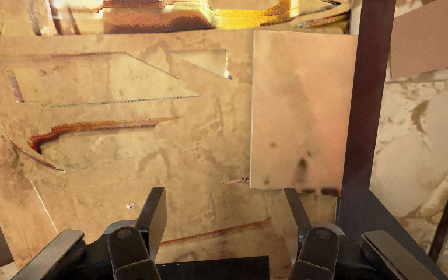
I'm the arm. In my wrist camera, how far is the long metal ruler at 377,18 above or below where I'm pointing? Up: 9.4 centimeters.
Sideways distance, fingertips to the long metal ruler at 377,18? Right: 12.1 centimeters.
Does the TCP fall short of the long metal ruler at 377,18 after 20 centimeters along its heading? No.
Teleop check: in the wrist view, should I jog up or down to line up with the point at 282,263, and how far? Down: 15.9 centimeters.
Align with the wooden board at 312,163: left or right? Right.
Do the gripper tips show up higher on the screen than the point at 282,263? Yes.
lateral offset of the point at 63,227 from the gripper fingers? Left: 16.9 centimeters.
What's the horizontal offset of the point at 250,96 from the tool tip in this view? Right: 2.4 centimeters.
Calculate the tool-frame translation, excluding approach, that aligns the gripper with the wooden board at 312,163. Right: 8.3 centimeters and down: 3.2 centimeters.
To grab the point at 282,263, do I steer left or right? Right.
